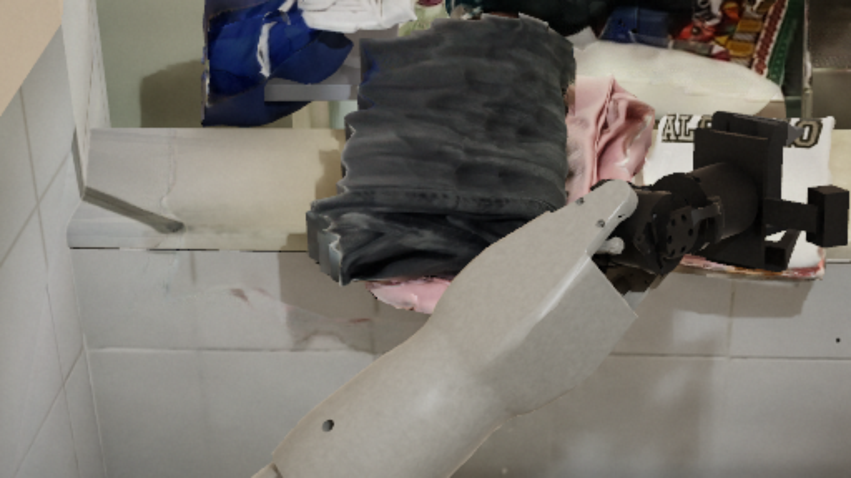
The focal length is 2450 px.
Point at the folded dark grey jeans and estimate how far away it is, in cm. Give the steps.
Pixel: (439, 165)
Opposite edges: (342, 150), (566, 150)
Size in pixels = 566 − 342 = 224 px
Real size ≈ 20.0 cm
Depth = focal length × real size ÷ size in pixels = 2450 × 20.0 ÷ 224 = 218.8 cm
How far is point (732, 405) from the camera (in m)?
2.368
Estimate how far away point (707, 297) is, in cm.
227.3
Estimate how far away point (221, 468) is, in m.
2.458
